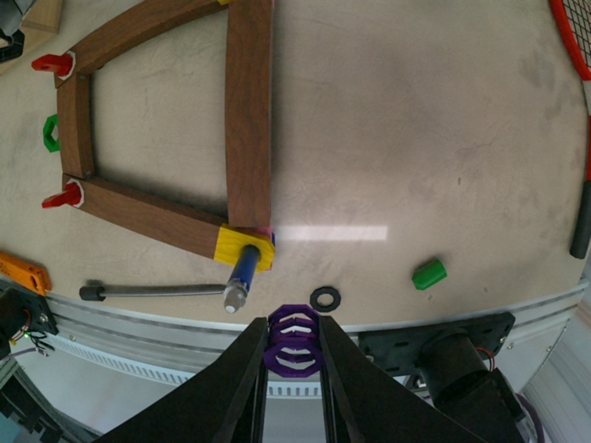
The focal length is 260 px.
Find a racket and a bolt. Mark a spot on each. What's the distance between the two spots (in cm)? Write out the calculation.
Racket: at (579, 236), depth ≈ 17.4 cm
Bolt: at (236, 297), depth ≈ 12.2 cm
Gap in the image plane ≈ 35.7 cm
Depth gap = 17.4 - 12.2 = 5.2 cm
Total distance = √(gap in the image plane² + depth gap²) = √(35.7² + 5.2²) = 36.1 cm
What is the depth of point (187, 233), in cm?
16.7
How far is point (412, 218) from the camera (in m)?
0.19
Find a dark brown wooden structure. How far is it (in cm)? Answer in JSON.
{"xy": [73, 113], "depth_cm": 13.6}
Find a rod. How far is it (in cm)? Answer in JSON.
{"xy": [93, 291], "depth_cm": 20.4}
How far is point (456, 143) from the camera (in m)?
0.17
